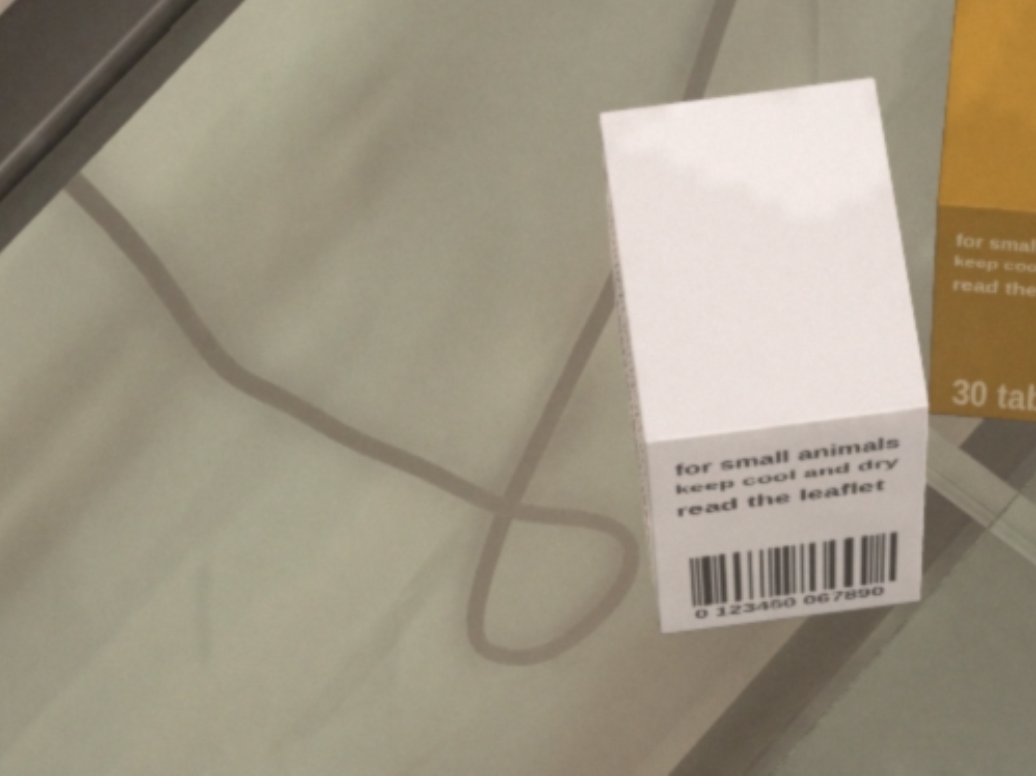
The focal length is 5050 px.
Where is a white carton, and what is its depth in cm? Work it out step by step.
Position in the image: (721, 210)
Opposite edges: (625, 374), (917, 336)
Apparent span = sqrt((917 - 625)^2 + (374 - 336)^2) = 294 px
Physical span: about 6.2 cm
Distance = focal length * physical span / apparent span = 5050 * 6.2 / 294 = 106.5 cm
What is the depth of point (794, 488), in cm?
108.6
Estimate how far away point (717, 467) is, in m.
1.071
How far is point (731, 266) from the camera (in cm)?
107.1
